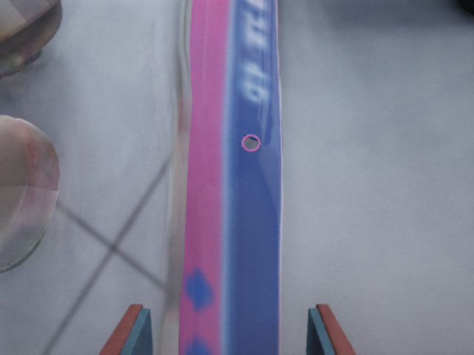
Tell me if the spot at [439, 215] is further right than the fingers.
yes
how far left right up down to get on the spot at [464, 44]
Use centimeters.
right 11.2 cm, up 10.8 cm
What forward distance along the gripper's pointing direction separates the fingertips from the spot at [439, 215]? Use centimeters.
~4.3 cm
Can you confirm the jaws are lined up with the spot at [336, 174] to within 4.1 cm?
no
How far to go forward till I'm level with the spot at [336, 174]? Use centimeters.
~5.6 cm
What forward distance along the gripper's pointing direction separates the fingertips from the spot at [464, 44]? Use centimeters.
~6.0 cm
